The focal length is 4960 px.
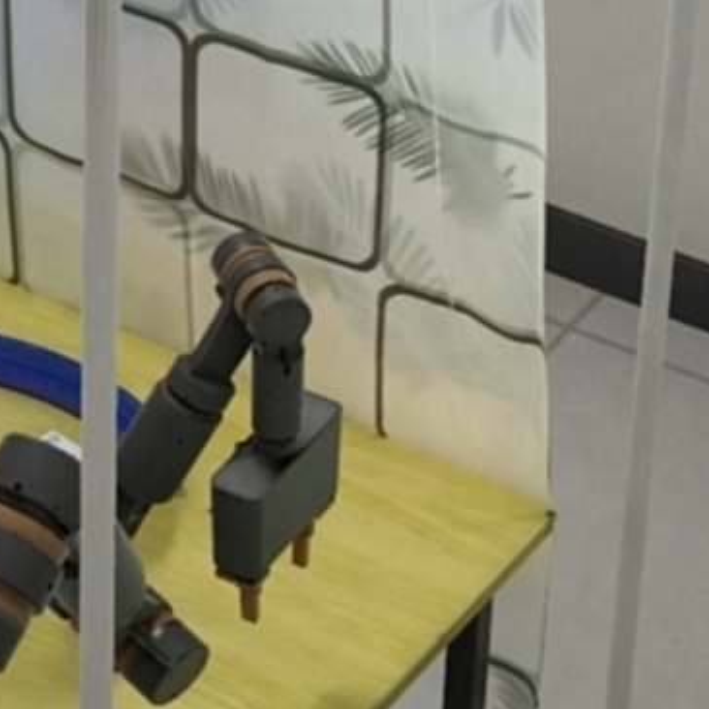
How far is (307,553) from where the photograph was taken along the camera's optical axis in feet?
13.58

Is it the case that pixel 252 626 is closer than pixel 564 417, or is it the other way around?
pixel 252 626

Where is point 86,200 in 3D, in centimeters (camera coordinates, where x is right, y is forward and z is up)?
(-17.7, 327.7, 10.2)

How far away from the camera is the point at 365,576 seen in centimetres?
432.5

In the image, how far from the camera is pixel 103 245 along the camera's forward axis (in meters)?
3.29

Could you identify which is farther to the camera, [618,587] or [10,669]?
[618,587]

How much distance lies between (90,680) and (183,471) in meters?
0.51

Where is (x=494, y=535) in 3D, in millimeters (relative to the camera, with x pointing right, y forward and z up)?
(124, 4376, -160)

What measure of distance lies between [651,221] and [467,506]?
33.7cm

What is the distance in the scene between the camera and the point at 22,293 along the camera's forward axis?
462.8cm

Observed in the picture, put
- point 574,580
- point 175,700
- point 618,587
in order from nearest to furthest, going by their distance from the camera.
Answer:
point 175,700
point 618,587
point 574,580

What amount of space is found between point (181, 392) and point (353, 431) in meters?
0.52

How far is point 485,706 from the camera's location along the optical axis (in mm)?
4540

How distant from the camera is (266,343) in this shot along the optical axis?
3940 mm

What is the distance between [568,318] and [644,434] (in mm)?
1487

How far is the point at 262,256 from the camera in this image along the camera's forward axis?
12.977 ft

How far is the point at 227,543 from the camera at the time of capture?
4.01 metres

